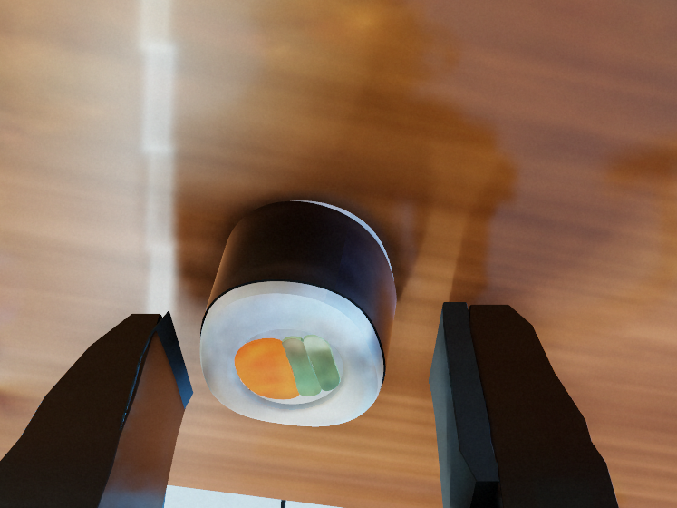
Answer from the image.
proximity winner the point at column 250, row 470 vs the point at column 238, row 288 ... point at column 238, row 288
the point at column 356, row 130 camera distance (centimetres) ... 12
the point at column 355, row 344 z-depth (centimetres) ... 11
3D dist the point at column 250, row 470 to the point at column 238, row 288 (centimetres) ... 8
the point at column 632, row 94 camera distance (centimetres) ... 11
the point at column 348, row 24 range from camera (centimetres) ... 11
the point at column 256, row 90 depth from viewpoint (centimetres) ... 11
